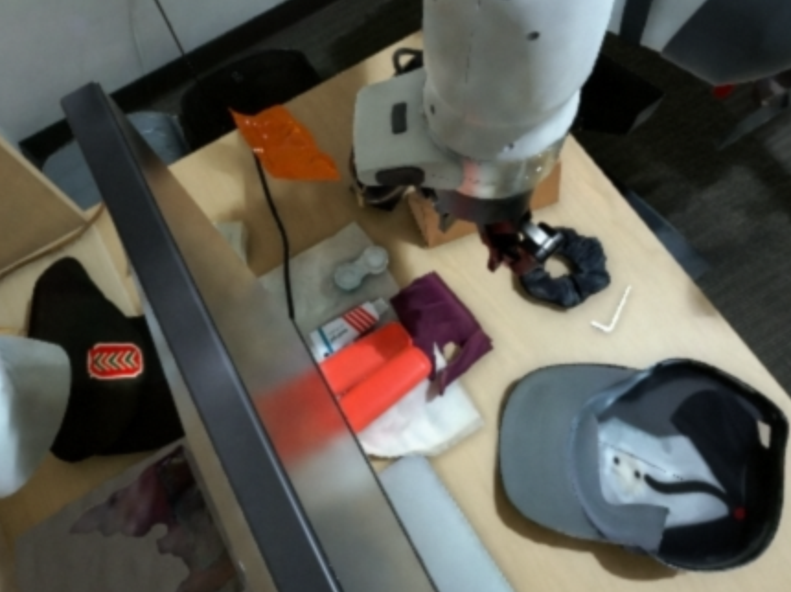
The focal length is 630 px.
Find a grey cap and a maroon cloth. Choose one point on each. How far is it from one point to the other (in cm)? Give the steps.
Grey cap: pixel (676, 442), depth ≈ 63.7 cm
Maroon cloth: pixel (425, 320), depth ≈ 70.0 cm
Gap across the image ≈ 27.1 cm
Depth gap = 70.0 - 63.7 = 6.3 cm
Straight-line distance = √(gap across the image² + depth gap²) = √(27.1² + 6.3²) = 27.8 cm
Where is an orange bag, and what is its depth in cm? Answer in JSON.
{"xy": [280, 135], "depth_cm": 73.6}
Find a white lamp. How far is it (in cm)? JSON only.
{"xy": [0, 403], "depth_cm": 40.5}
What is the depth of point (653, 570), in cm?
60.5
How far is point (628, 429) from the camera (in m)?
0.645
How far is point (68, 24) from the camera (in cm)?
143.7
